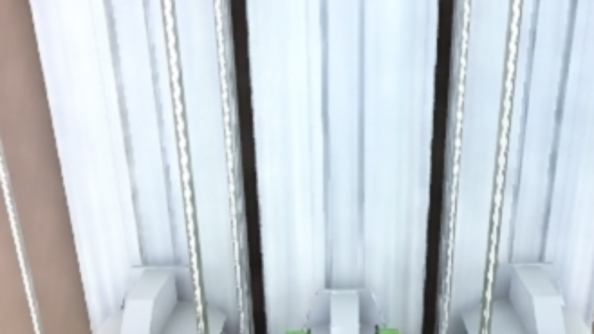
Q: Work out which of the spot at pixel column 58, row 271 and the spot at pixel column 145, row 141 is closer to the camera.
A: Closer: the spot at pixel column 145, row 141
Q: how far away is the spot at pixel column 298, row 102 from the camera in this shot
Measure in millimeters.
A: The camera is 183 millimeters from the spot at pixel column 298, row 102.
Q: How far away does the spot at pixel column 591, row 179 sit from the point where this was shot (millimeters)?
A: Roughly 184 millimeters.
Q: How far is the spot at pixel column 174, row 329 from where the picture was taken (millimeters)?
A: Estimated at 201 millimeters.
Q: Depth of the spot at pixel column 351, row 107 from the viewer (millimeters)?
A: It's roughly 183 millimeters from the lens.
Q: Where along the depth axis is the spot at pixel column 334, row 195, counting from the camera (millimeters)?
A: 197 millimeters, roughly.
Q: How far is the spot at pixel column 334, row 195 located from the spot at pixel column 591, row 179 (millimeters)?
A: Straight line: 101 millimeters.
